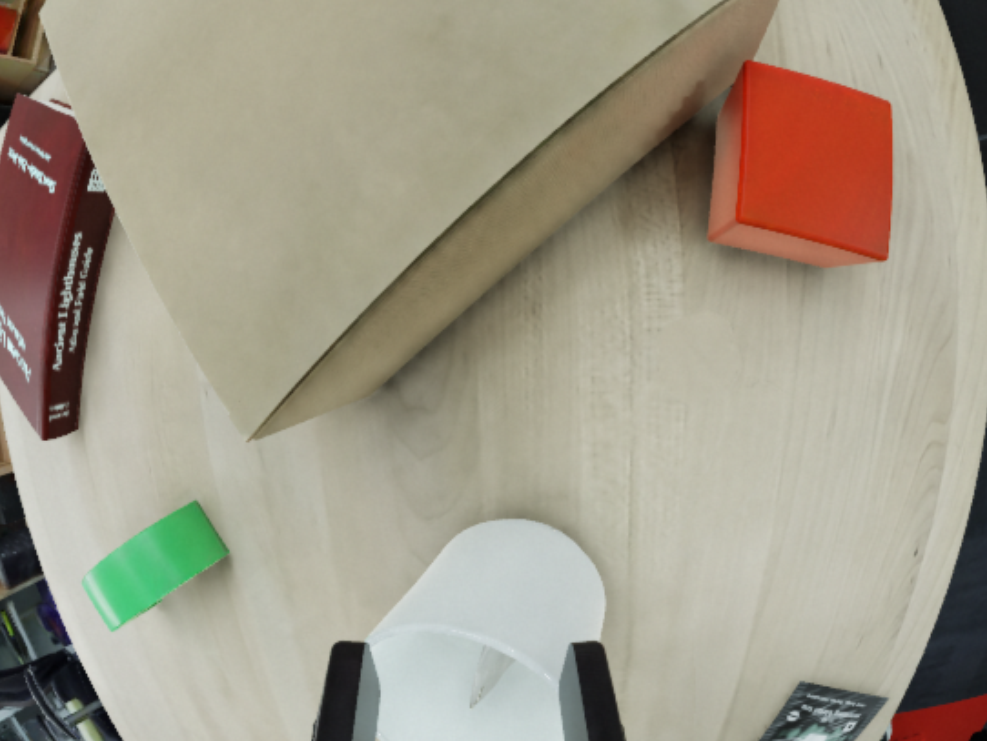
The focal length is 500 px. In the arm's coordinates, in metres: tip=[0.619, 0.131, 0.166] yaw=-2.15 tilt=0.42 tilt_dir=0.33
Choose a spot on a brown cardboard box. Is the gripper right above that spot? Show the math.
Brown cardboard box: at (243, 55)
Going straight down, the gripper lands at: (556, 483)
Error right in the image: about -0.084 m
Error up in the image: about 0.156 m
Image right, in the arm's axes = (cos(yaw), sin(yaw)) = (cos(-2.15), sin(-2.15)) = (-0.547, -0.837)
Image up, in the arm's axes = (-sin(yaw), cos(yaw)) = (0.837, -0.547)
Move = error right * image right + error up * image up = -0.084 * (-0.547, -0.837) + 0.156 * (0.837, -0.547) = (0.177, -0.015) m
Goal = tip + move = (0.619, 0.131) + (0.177, -0.015) = (0.796, 0.116) m
Length of the move = sqrt(0.177^2 + (-0.015)^2) = 0.178 m
Lined up (within 0.02 m)? 0.178 >= 0.02, so no
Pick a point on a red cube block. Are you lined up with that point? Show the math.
Red cube block: at (838, 179)
Going straight down, the gripper lands at: (556, 483)
Error right in the image: about 0.089 m
Error up in the image: about 0.114 m
Image right, in the arm's axes = (cos(yaw), sin(yaw)) = (cos(-2.15), sin(-2.15)) = (-0.547, -0.837)
Image up, in the arm's axes = (-sin(yaw), cos(yaw)) = (0.837, -0.547)
Move = error right * image right + error up * image up = 0.089 * (-0.547, -0.837) + 0.114 * (0.837, -0.547) = (0.047, -0.137) m
Goal = tip + move = (0.619, 0.131) + (0.047, -0.137) = (0.666, -0.006) m
Length of the move = sqrt(0.047^2 + (-0.137)^2) = 0.145 m
Lined up (within 0.02 m)? 0.145 >= 0.02, so no
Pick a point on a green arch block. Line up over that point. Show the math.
Green arch block: at (192, 537)
Going straight down, the gripper lands at: (556, 483)
Error right in the image: about -0.211 m
Error up in the image: about -0.064 m
Image right, in the arm's axes = (cos(yaw), sin(yaw)) = (cos(-2.15), sin(-2.15)) = (-0.547, -0.837)
Image up, in the arm's axes = (-sin(yaw), cos(yaw)) = (0.837, -0.547)
Move = error right * image right + error up * image up = -0.211 * (-0.547, -0.837) + (-0.064) * (0.837, -0.547) = (0.062, 0.212) m
Goal = tip + move = (0.619, 0.131) + (0.062, 0.212) = (0.681, 0.343) m
Length of the move = sqrt(0.062^2 + 0.212^2) = 0.221 m
Lined up already (within 0.02 m)? 0.221 >= 0.02, so no
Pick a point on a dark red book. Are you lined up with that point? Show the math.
Dark red book: at (22, 252)
Going straight down, the gripper lands at: (556, 483)
Error right in the image: about -0.387 m
Error up in the image: about 0.129 m
Image right, in the arm's axes = (cos(yaw), sin(yaw)) = (cos(-2.15), sin(-2.15)) = (-0.547, -0.837)
Image up, in the arm's axes = (-sin(yaw), cos(yaw)) = (0.837, -0.547)
Move = error right * image right + error up * image up = -0.387 * (-0.547, -0.837) + 0.129 * (0.837, -0.547) = (0.320, 0.253) m
Goal = tip + move = (0.619, 0.131) + (0.320, 0.253) = (0.939, 0.384) m
Length of the move = sqrt(0.320^2 + 0.253^2) = 0.408 m
Lined up (within 0.02 m)? 0.408 >= 0.02, so no
